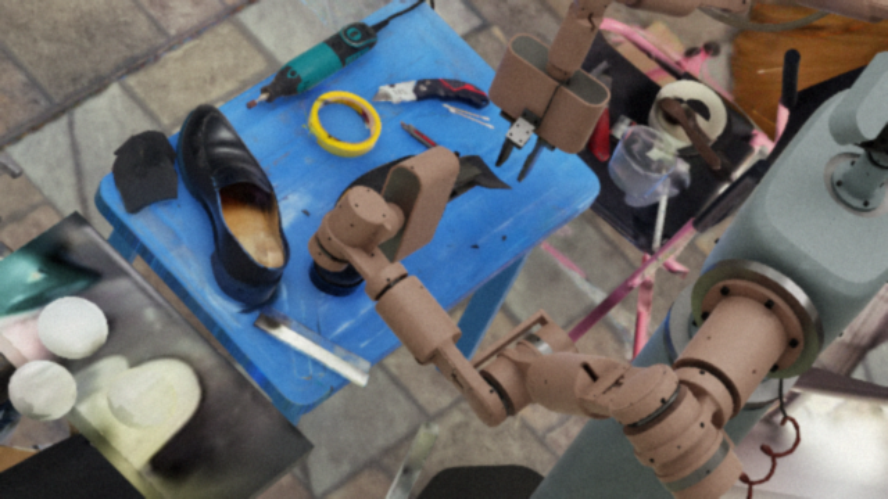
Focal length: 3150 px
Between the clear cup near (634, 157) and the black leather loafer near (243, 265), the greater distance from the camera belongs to the clear cup.
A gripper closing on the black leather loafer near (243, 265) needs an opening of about 9 centimetres.
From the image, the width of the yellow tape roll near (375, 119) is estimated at 10 centimetres.
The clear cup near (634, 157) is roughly 10 centimetres across.
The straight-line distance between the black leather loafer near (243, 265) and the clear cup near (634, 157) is 88 centimetres.
